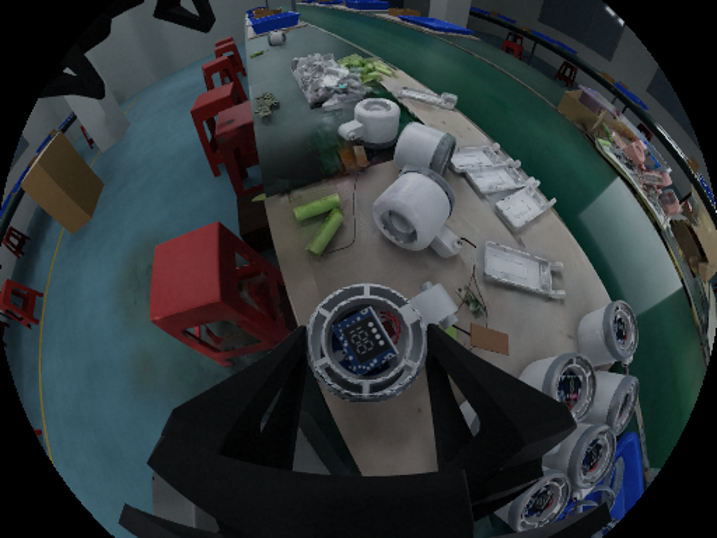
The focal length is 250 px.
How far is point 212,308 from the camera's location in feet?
1.62

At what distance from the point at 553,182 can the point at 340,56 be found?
1.983 feet

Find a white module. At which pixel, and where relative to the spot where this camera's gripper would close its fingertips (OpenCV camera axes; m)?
[352, 355], offset (-0.007, 0.006, -0.012)

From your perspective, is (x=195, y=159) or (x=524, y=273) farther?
(x=195, y=159)

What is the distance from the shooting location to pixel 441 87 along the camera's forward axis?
0.42 metres

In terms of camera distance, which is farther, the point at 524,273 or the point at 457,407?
the point at 524,273

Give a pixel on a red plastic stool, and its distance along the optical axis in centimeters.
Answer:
(200, 283), 49.4 centimeters

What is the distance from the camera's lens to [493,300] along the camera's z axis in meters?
0.21

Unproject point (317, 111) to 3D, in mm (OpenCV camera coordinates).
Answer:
(-69, -265, 359)

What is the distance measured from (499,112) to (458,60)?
0.35m

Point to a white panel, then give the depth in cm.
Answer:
[537,279], 21.2 cm

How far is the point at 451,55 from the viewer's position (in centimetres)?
55.8

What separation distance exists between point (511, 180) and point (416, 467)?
0.34 metres

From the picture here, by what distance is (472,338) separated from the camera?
0.12m

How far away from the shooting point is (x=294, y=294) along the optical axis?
0.699ft

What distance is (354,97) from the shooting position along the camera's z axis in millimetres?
367

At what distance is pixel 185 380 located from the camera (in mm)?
810

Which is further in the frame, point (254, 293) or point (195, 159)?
point (195, 159)

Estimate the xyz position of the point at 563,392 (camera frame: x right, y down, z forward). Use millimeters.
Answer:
(152, 92, 125)

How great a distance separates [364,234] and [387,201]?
5.6 cm
